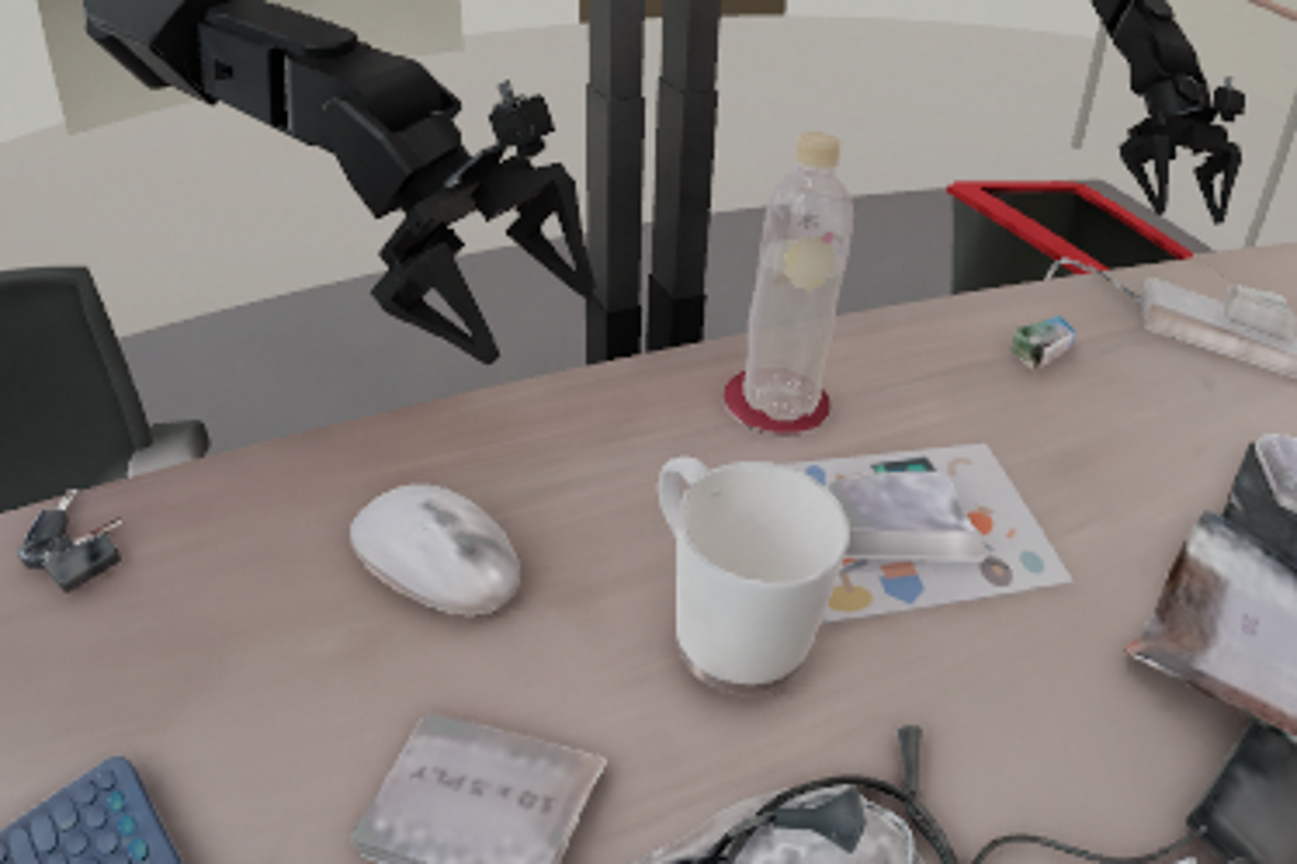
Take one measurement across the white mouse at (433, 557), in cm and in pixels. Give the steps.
Real span ≈ 7.5 cm
Opposite edges: (412, 599), (464, 496)
Span in pixels = sqrt((464 - 412)^2 + (599 - 496)^2) = 115 px
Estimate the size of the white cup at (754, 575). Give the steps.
Real span ≈ 13.0 cm
Opposite edges: (754, 461), (754, 693)
Span in pixels = 693 - 461 = 232 px
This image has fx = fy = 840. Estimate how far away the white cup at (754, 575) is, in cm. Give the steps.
Distance from the camera = focal length * real span / span in pixels = 840 * 13.0 / 232 = 47.1 cm
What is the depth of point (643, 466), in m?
0.61
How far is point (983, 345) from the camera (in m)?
0.75
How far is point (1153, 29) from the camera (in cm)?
67.1
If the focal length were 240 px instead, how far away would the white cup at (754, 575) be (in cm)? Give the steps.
Distance from the camera = focal length * real span / span in pixels = 240 * 13.0 / 232 = 13.4 cm
